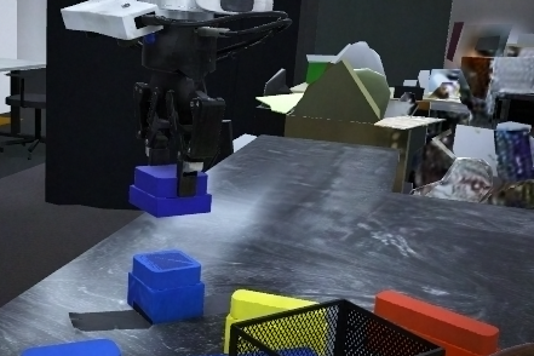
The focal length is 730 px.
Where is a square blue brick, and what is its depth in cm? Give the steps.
Location: (177, 285)
Edge pixels: (127, 292), (202, 282)
Size in pixels = sqrt((202 - 127)^2 + (292 - 282)^2) = 76 px
Real size: about 8.8 cm
Distance = focal length * real size / size in pixels = 730 * 8.8 / 76 = 84.5 cm
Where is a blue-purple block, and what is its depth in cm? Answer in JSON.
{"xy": [161, 184], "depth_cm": 72.2}
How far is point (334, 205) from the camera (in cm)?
132.2
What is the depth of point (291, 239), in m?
1.11
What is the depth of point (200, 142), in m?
0.69
